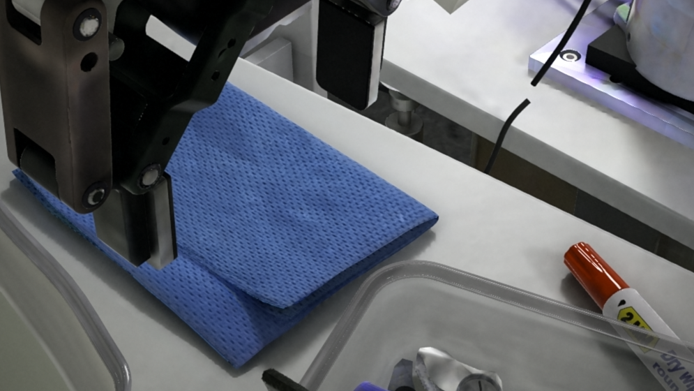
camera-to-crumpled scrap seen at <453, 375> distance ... 0.44 m.
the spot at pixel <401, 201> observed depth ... 0.53 m.
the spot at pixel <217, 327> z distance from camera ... 0.47 m.
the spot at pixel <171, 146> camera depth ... 0.26 m.
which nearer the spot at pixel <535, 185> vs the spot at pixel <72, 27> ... The spot at pixel <72, 27>.
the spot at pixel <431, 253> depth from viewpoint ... 0.52 m.
